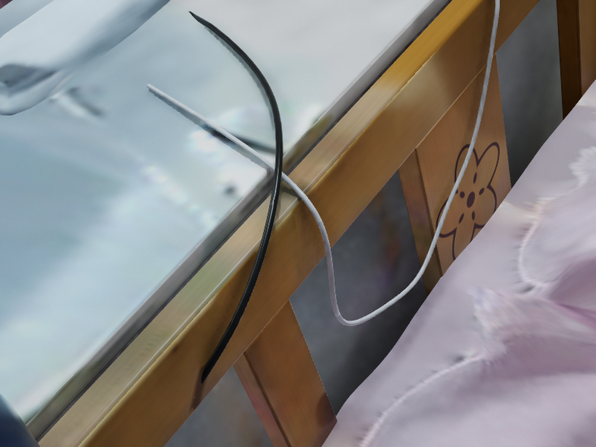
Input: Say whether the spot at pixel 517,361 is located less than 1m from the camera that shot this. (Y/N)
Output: Y.
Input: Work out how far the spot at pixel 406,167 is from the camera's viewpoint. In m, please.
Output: 0.596
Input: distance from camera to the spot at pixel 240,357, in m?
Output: 0.490
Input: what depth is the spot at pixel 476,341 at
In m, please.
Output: 0.595
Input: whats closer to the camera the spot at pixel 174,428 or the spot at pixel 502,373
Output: spot at pixel 174,428
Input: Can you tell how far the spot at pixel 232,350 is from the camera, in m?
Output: 0.471
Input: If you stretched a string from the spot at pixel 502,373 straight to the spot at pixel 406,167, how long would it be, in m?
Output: 0.160
